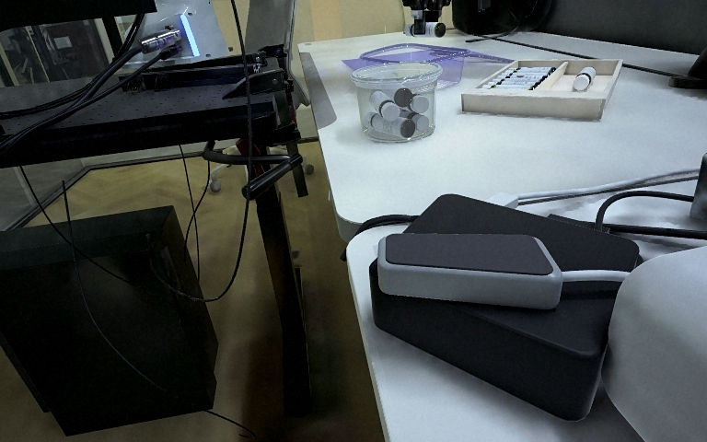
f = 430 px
Looking at this picture, how long is the small rectangular block?
A. 5 cm
B. 8 cm
C. 15 cm
-> B.
